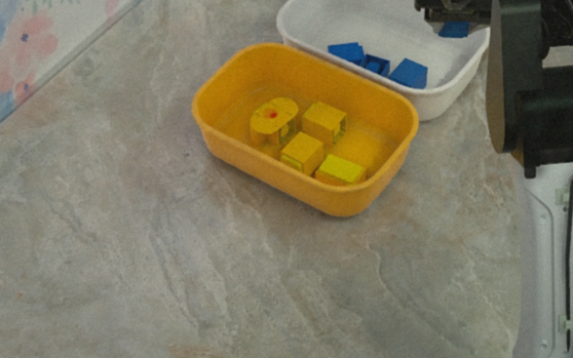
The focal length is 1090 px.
dist pixel (376, 281) to the yellow toy brick at (282, 122): 23 cm
sensor-to-yellow toy brick at (282, 122) distance: 127 cm
depth at pixel (460, 244): 119 cm
pixel (398, 310) z distance from camera: 114 cm
measured depth of pixel (308, 169): 124 cm
pixel (362, 166) depth from viewpoint: 126 cm
estimated 3D distance, pixel (308, 169) to pixel (460, 244): 19 cm
